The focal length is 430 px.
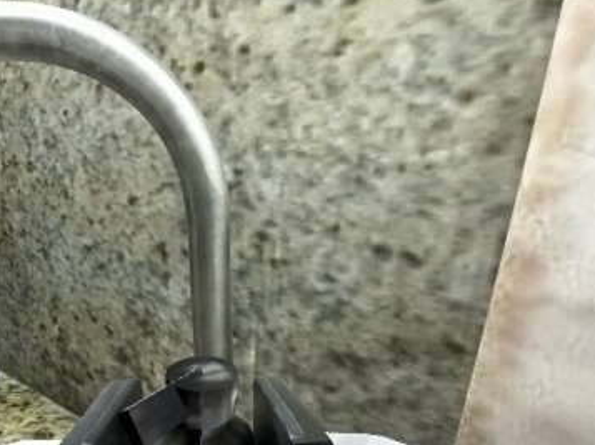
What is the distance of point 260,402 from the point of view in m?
0.084

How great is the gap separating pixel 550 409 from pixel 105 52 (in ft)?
0.792

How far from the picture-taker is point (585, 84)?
0.189 meters

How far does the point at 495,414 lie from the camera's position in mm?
194

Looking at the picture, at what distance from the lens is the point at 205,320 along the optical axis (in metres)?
0.237

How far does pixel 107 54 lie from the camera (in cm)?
19.7

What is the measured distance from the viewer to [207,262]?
231 mm

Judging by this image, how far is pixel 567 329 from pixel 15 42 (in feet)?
0.848

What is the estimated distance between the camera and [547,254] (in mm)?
191

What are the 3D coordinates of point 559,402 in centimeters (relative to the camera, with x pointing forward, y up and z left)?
(18.6, -7.3, -9.7)

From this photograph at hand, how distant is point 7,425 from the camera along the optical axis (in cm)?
38.2

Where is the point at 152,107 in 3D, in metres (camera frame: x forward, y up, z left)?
(0.209, 0.055, 0.074)

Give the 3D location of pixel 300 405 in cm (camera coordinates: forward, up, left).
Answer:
(7.6, -3.3, 0.0)

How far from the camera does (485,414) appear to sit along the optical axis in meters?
0.196
